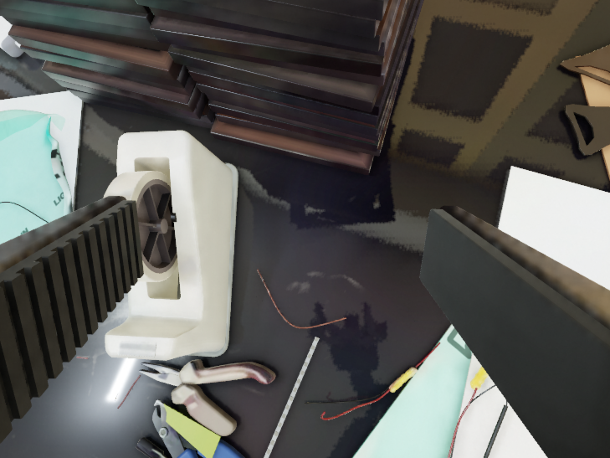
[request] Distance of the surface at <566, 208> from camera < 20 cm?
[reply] no
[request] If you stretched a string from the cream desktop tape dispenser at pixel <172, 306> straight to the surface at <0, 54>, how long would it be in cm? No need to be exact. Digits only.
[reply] 44
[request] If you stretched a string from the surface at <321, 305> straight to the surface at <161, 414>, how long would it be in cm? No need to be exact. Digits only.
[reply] 18
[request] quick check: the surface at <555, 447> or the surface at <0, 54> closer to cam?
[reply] surface at <555, 447>
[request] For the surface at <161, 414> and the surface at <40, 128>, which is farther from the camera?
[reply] surface at <40, 128>
